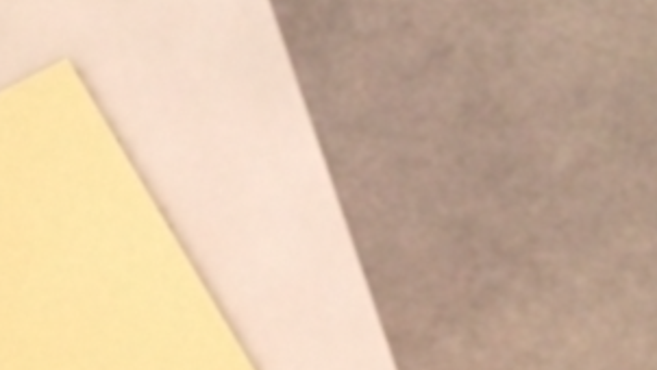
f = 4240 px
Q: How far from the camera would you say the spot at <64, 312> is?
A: Close to 2.81 meters.
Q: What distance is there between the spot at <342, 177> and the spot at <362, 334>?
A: Somewhere around 0.85 meters.
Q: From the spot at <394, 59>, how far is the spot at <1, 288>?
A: About 0.94 meters apart.
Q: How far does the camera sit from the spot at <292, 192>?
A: I'd say 2.86 meters.
